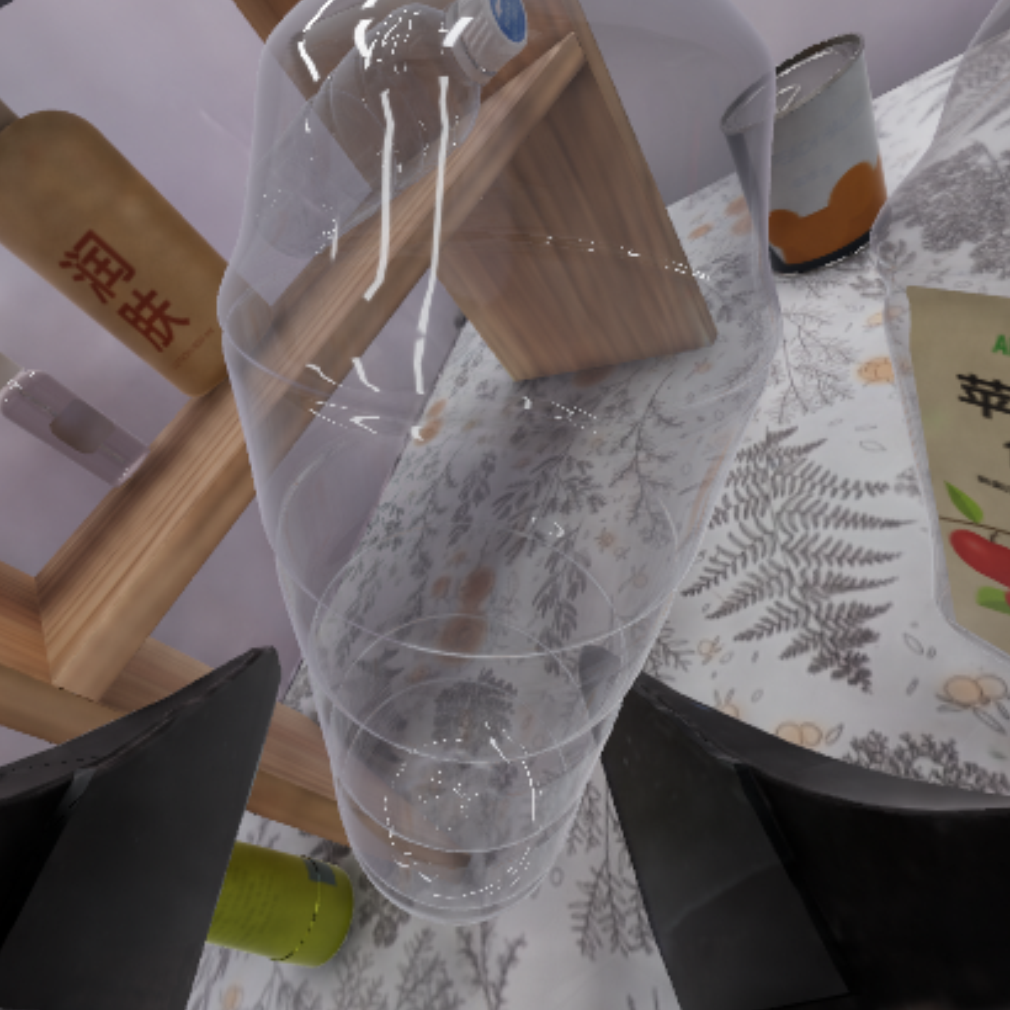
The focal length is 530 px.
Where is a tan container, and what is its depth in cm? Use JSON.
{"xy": [62, 190], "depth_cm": 24.4}
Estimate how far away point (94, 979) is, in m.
0.073
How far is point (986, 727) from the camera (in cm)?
18.5
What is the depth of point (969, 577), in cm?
16.1
